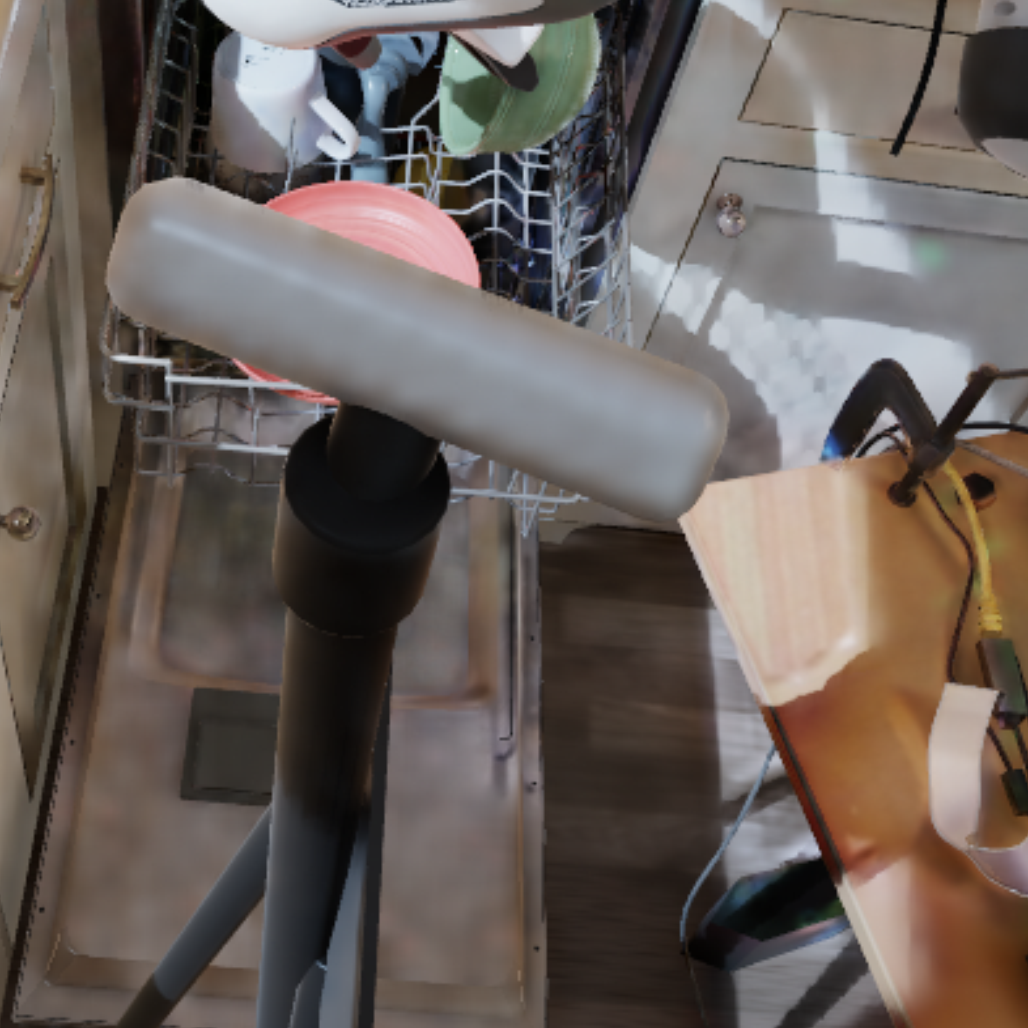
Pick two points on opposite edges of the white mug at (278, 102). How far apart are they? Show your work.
Physical span ≈ 9.9 cm
Opposite edges: (212, 100), (334, 105)
Span in pixels = √((334 − 212)² + (105 − 100)²) = 122 px
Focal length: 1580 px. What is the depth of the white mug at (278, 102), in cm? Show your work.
Depth = focal length × physical span / span in pixels = 1580 × 9.9 / 122 = 128.2 cm
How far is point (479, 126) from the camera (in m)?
1.165
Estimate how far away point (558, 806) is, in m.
1.722
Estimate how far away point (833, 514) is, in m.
1.039
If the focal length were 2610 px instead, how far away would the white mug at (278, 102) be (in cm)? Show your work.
Depth = focal length × physical span / span in pixels = 2610 × 9.9 / 122 = 211.8 cm
